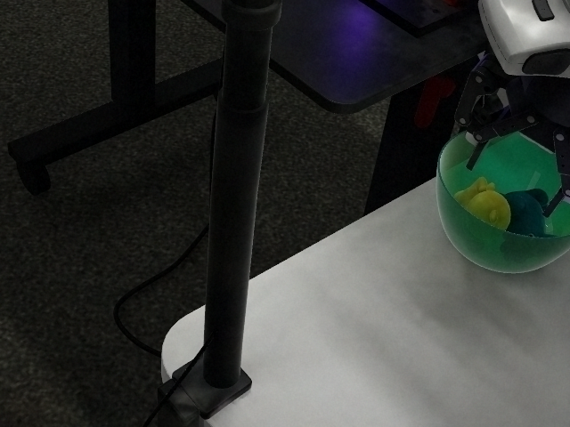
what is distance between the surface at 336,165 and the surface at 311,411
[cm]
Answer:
approximately 121.0 centimeters
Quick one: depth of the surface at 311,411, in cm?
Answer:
approximately 69.8 centimeters
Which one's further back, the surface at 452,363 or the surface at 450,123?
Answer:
the surface at 450,123
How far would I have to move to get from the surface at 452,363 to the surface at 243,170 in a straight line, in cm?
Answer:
approximately 31.4 centimeters
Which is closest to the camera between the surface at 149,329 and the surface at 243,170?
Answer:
the surface at 243,170
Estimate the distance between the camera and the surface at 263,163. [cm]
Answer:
approximately 185.7 centimeters
